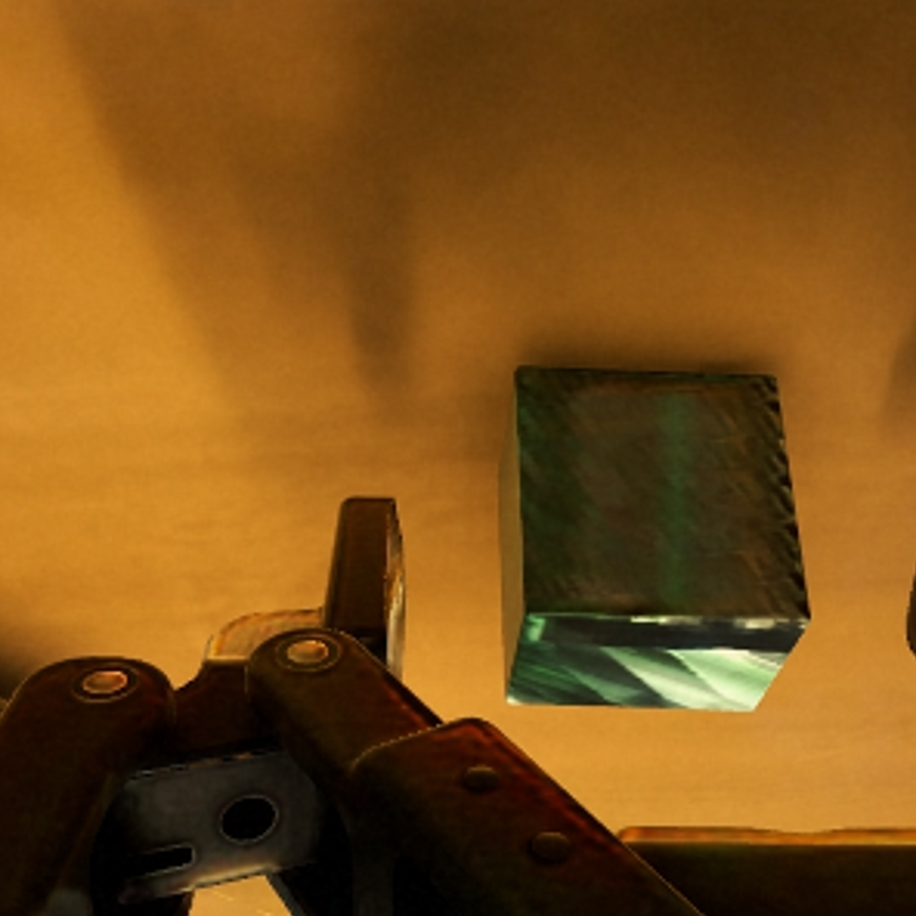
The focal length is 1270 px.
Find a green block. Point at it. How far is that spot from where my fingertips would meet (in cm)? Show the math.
Where the fingertips would meet: pixel (650, 541), depth ≈ 17.1 cm
Green block: pixel (676, 502), depth ≈ 17.1 cm
Forward = object depth - fingertip depth = 17.1 - 17.1 = 0.0 cm
Right of the fingertips ≈ 0.3 cm
Down from the fingertips ≈ -0.5 cm
Total distance = √(forward² + right² + down²) = √(0.0² + 0.3² + (-0.5)²) = 0.6 cm
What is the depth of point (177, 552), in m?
0.230
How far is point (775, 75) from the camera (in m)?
0.139
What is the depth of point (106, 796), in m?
0.105
